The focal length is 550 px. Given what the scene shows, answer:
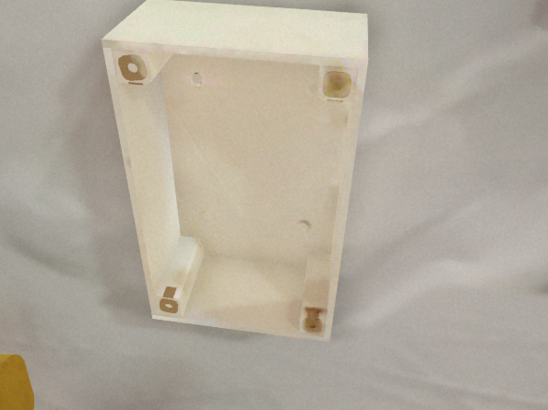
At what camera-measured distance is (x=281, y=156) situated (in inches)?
7.62

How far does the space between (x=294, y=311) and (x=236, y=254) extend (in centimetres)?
3.6

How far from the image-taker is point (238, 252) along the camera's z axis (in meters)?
0.227

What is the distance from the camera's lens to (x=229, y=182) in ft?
0.671

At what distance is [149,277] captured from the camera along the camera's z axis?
0.194 m

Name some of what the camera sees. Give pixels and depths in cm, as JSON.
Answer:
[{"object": "white box", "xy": [219, 156], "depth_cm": 19.7}]

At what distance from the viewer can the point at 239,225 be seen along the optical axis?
8.54 inches

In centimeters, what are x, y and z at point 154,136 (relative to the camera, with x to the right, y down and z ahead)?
(-4.0, -2.3, 18.0)

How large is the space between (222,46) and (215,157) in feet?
0.215

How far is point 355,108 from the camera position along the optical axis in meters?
0.141

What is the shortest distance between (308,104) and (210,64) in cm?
3.4

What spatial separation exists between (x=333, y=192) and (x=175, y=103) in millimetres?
64

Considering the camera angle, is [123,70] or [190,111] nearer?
[123,70]

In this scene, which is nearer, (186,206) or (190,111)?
(190,111)

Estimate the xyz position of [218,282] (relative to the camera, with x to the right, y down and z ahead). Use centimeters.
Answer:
(-2.2, 3.1, 22.0)

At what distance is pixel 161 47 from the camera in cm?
13.8

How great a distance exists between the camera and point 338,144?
7.37 inches
